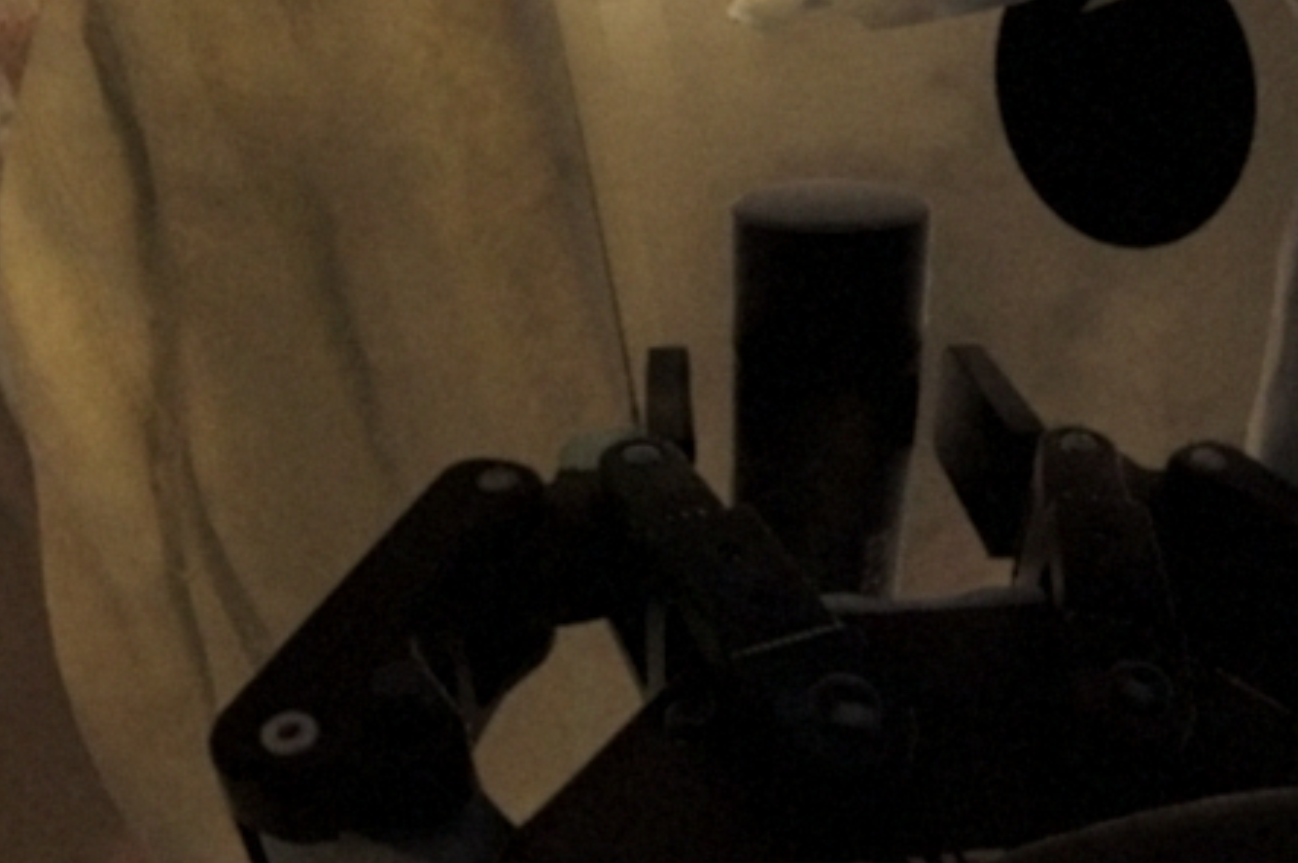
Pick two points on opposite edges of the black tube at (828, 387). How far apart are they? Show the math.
Physical span: about 3.1 cm
Endpoints: (732, 387), (921, 387)
Span in the image = 921 - 732 = 189 px
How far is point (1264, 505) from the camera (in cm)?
10.5
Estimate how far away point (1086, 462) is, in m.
0.118
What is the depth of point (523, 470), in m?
0.123
